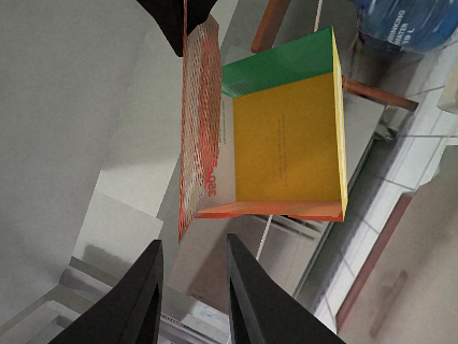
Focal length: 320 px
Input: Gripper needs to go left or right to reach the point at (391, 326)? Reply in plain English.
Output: I'd say right.
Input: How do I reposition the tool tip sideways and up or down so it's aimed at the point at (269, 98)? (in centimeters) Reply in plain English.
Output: Adjust 5.4 cm to the right and 0.8 cm up.
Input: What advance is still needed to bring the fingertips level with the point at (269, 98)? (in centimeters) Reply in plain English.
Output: 14.9 cm.
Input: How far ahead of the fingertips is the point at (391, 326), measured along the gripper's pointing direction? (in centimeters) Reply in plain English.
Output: 6.8 cm forward.
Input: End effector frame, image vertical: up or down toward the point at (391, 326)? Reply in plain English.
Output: Direction: down.
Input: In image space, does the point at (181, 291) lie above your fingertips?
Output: No.
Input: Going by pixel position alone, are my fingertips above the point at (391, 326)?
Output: Yes.
